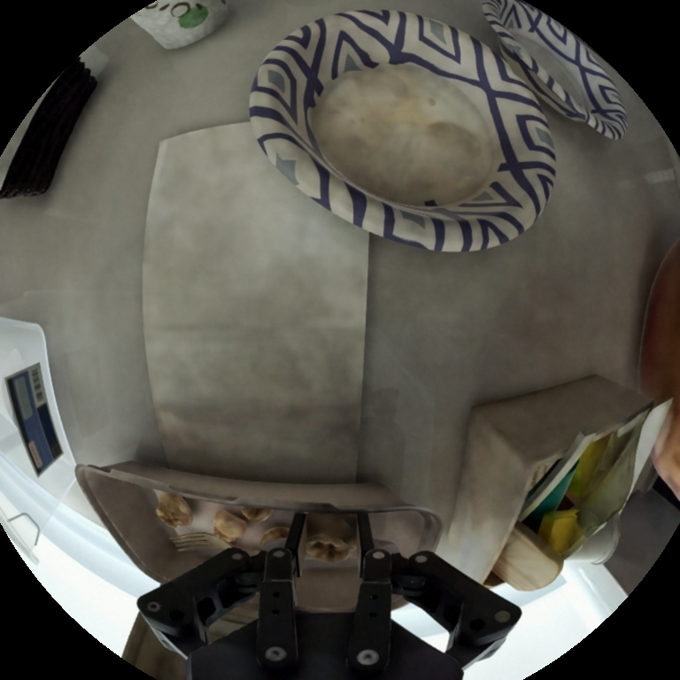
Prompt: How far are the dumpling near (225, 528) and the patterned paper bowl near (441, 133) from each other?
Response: approx. 28 cm

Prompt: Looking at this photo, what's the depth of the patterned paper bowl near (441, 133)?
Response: approx. 11 cm

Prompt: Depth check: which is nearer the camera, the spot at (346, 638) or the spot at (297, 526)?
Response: the spot at (346, 638)

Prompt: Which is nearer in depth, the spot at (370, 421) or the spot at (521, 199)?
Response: the spot at (521, 199)

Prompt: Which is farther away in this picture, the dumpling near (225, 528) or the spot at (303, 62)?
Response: the dumpling near (225, 528)

